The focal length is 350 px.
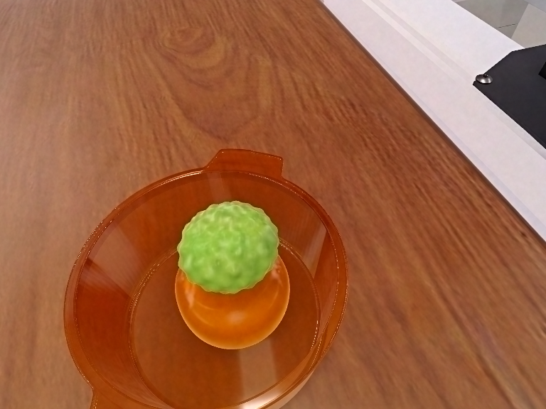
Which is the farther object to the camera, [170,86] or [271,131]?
[170,86]

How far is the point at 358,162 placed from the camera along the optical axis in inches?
7.24

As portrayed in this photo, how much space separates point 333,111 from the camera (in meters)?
0.211

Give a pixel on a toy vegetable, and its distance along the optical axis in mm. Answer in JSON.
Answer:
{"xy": [237, 297], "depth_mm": 112}

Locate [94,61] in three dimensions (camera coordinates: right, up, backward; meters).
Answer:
(-0.131, 0.106, -0.259)

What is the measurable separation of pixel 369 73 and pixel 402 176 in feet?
0.306

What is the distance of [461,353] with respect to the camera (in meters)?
0.124

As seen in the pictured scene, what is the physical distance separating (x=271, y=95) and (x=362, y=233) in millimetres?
114

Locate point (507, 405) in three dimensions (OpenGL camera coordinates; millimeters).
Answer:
(76, -65, -114)

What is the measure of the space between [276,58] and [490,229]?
0.579 feet

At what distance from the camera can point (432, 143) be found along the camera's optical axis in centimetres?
19.1

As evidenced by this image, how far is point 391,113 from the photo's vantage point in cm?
20.8

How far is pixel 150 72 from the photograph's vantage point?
9.71 inches

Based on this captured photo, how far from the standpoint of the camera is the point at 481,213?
0.161 m

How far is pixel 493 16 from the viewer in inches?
15.44

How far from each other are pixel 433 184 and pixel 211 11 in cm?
24.3

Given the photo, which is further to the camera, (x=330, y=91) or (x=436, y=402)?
(x=330, y=91)
